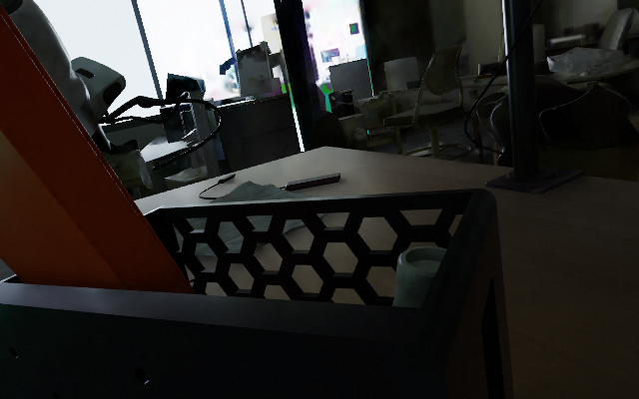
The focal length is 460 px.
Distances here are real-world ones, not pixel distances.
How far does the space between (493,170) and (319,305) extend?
614mm

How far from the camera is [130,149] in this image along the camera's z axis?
0.621 meters

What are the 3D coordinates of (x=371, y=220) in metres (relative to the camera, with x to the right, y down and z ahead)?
(0.061, 0.025, 0.540)

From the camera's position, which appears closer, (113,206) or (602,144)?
(113,206)

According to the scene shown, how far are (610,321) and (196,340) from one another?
280mm

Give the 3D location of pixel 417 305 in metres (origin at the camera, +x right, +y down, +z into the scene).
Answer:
(0.024, 0.026, 0.116)

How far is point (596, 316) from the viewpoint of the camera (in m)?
0.289

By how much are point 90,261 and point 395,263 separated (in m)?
0.091

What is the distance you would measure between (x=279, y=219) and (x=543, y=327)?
0.683 feet

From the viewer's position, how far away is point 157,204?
0.846 metres

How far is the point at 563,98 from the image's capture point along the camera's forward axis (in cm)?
87.8

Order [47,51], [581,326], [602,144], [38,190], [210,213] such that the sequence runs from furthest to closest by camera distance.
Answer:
[602,144]
[47,51]
[581,326]
[210,213]
[38,190]

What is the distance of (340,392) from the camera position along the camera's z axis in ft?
0.261

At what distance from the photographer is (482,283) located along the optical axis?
0.348 feet

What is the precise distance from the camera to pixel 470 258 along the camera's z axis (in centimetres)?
9.8

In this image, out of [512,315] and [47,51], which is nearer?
[512,315]

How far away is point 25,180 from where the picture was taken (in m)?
0.096
